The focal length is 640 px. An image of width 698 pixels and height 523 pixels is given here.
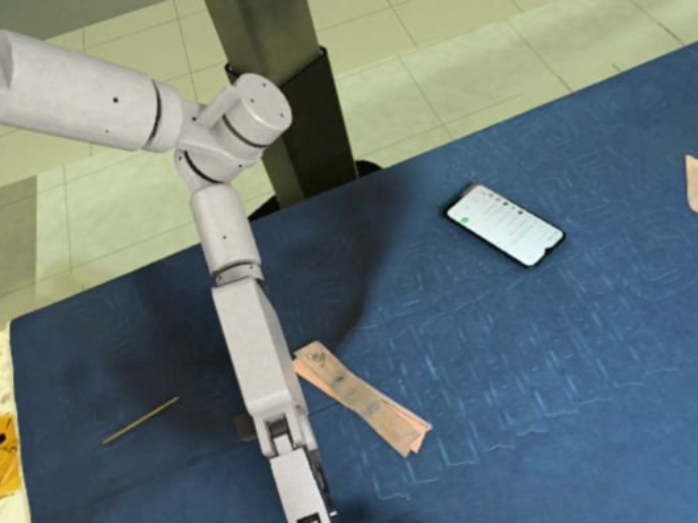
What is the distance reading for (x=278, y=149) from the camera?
48.17 inches

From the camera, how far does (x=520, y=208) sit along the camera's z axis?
862 millimetres

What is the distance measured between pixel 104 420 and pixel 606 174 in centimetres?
74.1

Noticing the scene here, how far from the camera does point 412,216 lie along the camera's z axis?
2.963 feet

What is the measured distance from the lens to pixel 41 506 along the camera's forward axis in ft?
2.424

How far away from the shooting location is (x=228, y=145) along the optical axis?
2.151ft

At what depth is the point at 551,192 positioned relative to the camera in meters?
0.882

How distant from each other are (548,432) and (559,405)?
0.036 metres

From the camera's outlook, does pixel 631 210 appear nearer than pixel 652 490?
No

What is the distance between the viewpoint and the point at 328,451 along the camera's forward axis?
2.337ft

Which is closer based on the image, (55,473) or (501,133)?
(55,473)

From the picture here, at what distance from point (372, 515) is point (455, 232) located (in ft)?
1.293

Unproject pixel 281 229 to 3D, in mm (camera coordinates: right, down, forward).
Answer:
(-98, -45, 935)

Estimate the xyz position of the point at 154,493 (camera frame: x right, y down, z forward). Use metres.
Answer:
(-0.222, 0.266, 0.722)

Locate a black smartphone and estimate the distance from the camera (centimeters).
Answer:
(481, 208), 87.5 centimeters

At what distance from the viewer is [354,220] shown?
919mm

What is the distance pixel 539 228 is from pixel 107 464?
615 millimetres
